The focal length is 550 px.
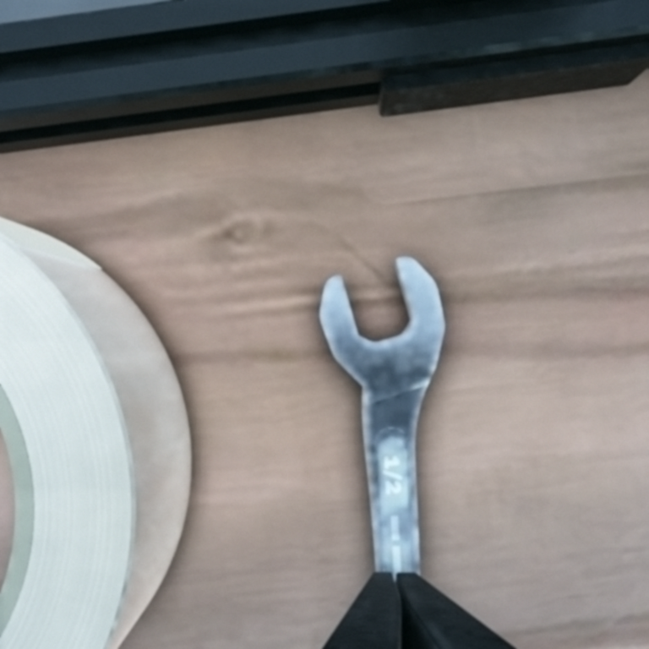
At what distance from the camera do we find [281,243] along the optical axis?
13.1 centimetres

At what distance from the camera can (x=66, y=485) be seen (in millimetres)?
92

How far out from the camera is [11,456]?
0.092m

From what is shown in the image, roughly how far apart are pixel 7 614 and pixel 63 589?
0.034ft

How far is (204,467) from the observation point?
130 mm

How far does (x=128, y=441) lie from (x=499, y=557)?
0.089 m

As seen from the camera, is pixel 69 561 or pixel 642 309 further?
pixel 642 309

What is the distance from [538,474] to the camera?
129mm

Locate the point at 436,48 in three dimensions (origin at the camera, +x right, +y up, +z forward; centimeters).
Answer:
(2.3, 5.6, 11.1)

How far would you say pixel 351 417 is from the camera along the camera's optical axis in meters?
0.130

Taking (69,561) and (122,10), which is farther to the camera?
(122,10)

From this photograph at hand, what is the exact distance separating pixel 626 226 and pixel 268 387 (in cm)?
9.3

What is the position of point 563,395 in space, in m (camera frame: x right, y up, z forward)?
(0.056, -0.017, 0.129)

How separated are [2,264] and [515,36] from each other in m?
0.106

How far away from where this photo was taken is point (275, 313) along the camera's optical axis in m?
0.131

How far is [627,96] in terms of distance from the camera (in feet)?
0.428

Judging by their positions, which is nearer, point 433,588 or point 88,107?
point 433,588

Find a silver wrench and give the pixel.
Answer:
(387, 448)
